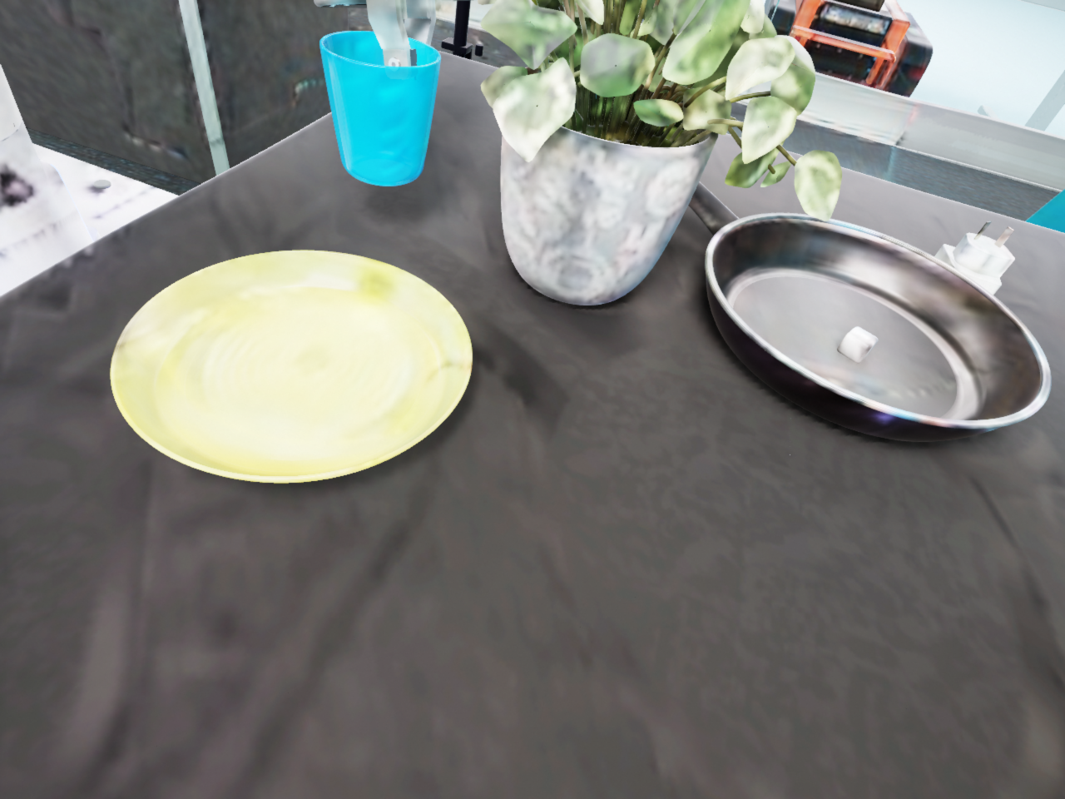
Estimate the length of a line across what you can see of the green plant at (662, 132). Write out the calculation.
Physical size ≈ 17.2 cm
Edge pixels: (500, 158), (802, 110)
Size in pixels = √((802 - 500)² + (158 - 110)²) = 306 px
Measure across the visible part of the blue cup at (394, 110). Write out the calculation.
Physical size ≈ 6.6 cm
Edge pixels: (329, 101), (432, 116)
Size in pixels = √((432 - 329)² + (116 - 101)²) = 104 px
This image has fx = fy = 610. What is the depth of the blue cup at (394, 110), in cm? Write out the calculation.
Distance from the camera = focal length × physical size / size in pixels = 610 × 6.6 / 104 = 38.7 cm
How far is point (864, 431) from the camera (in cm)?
37.6
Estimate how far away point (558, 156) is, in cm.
34.3
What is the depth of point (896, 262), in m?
0.504
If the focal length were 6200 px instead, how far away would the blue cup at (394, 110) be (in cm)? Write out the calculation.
Distance from the camera = focal length × physical size / size in pixels = 6200 × 6.6 / 104 = 393.5 cm
